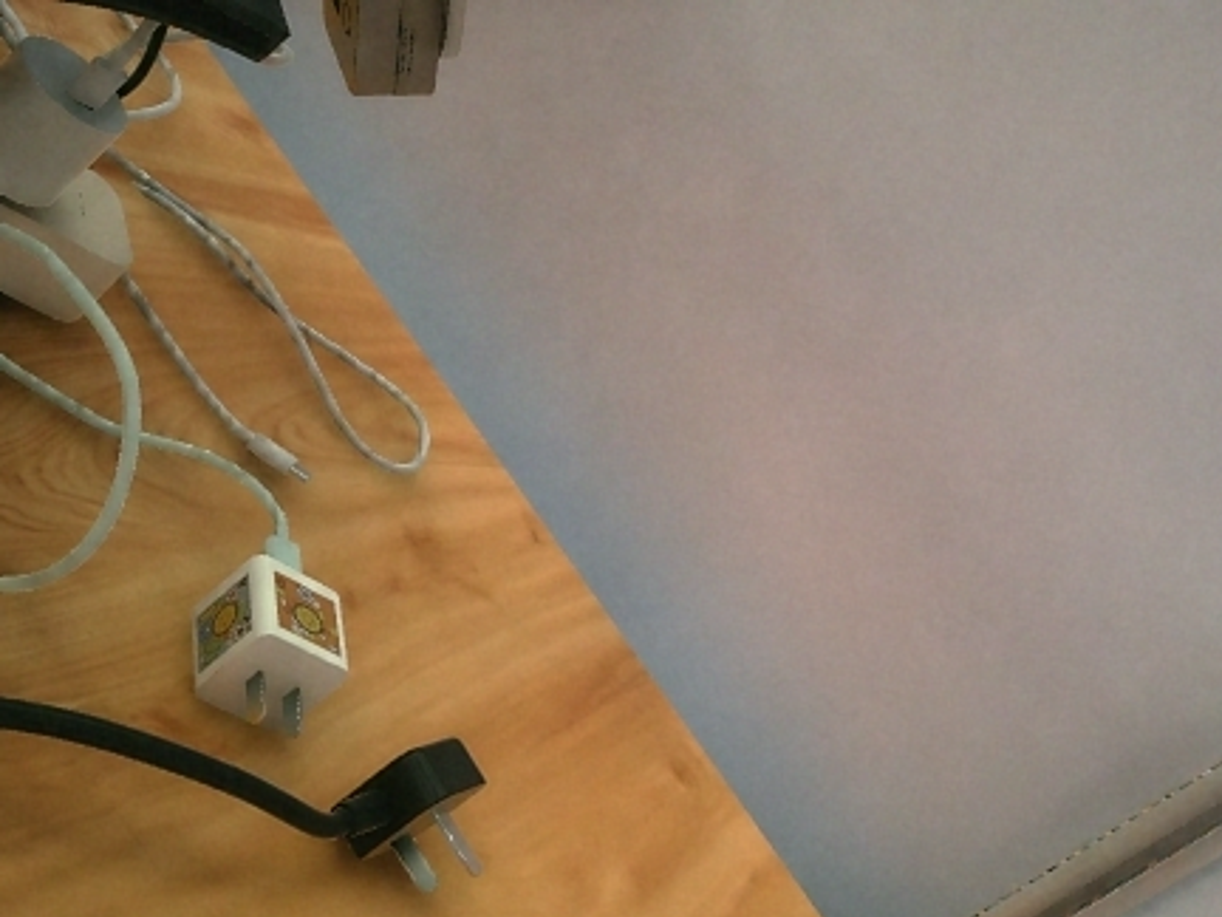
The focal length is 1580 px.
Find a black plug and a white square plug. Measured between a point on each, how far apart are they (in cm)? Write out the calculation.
Black plug: pixel (411, 791), depth ≈ 43.8 cm
White square plug: pixel (289, 638), depth ≈ 43.4 cm
Difference in the image plane ≈ 5.4 cm
Depth difference = 43.8 − 43.4 = 0.4 cm
Total distance = √(difference in the image plane² + depth difference²) = √(5.4² + 0.4²) = 5.4 cm
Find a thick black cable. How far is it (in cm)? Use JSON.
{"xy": [247, 791], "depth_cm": 38.6}
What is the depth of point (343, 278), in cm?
69.1
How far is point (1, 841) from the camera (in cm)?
35.5
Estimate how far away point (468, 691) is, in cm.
56.1
